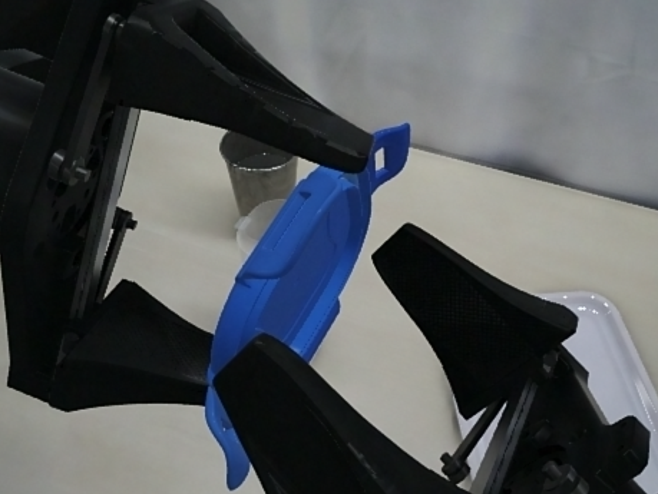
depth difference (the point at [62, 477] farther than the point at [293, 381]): 463 mm.
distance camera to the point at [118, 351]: 236 mm.
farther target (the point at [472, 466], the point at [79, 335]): The point at [472, 466].
